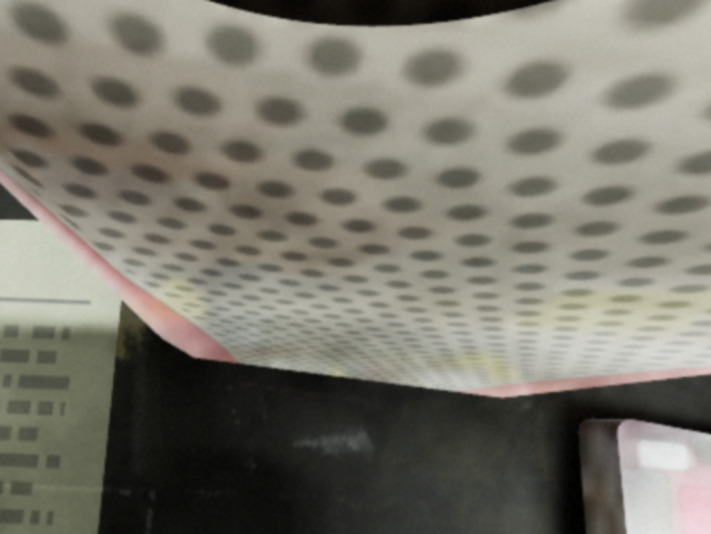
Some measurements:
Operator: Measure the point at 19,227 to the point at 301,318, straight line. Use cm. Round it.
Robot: Roughly 11 cm
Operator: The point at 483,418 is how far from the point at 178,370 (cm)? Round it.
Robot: Roughly 8 cm
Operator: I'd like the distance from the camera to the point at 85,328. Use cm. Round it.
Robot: Roughly 12 cm
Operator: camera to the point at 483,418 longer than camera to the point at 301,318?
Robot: Yes
